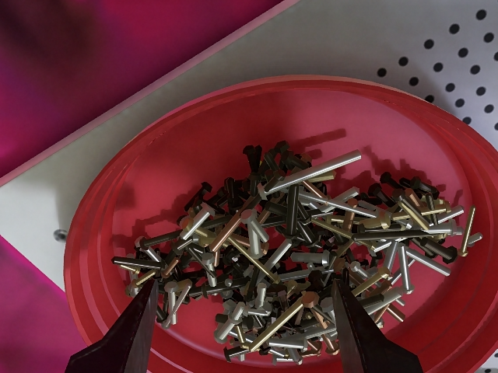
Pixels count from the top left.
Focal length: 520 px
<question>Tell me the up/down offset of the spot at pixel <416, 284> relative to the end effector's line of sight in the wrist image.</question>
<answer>27 mm down</answer>
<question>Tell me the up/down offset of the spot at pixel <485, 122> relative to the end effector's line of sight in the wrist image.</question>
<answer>34 mm up</answer>
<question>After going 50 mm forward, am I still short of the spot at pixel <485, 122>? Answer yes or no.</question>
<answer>no</answer>
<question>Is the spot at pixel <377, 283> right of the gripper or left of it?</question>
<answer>right</answer>
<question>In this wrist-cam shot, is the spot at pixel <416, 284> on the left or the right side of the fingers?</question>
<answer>right</answer>
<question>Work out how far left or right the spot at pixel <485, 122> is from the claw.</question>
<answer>72 mm right</answer>
